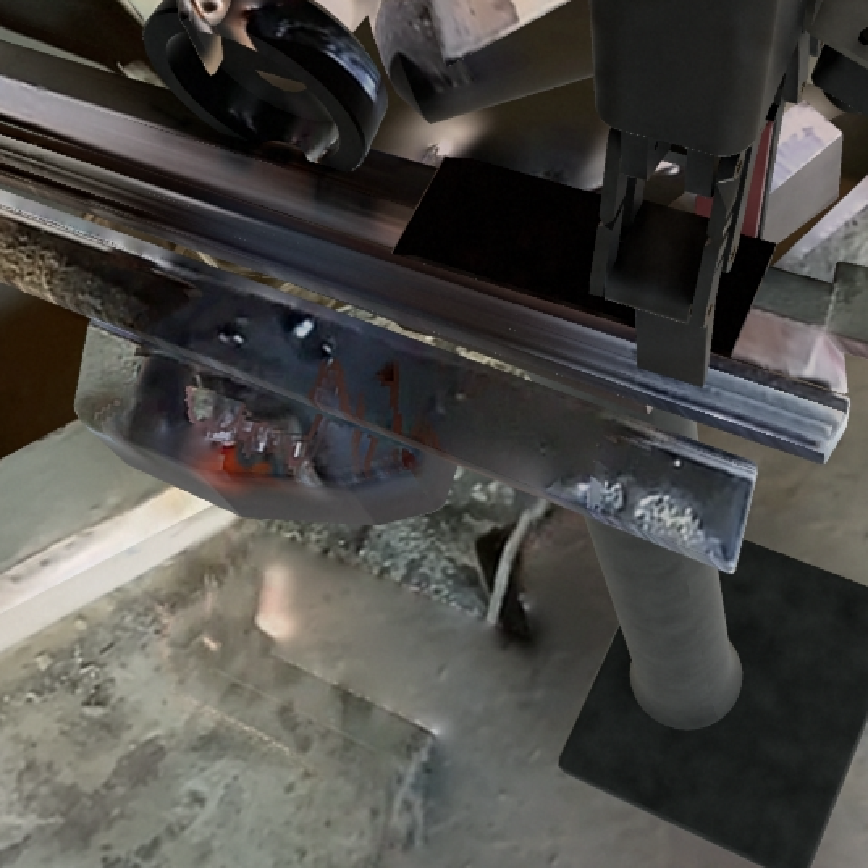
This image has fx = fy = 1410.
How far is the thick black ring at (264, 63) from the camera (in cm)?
52.9
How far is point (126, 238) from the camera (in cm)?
66.3
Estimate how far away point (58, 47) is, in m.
2.05
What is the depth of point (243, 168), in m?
0.60
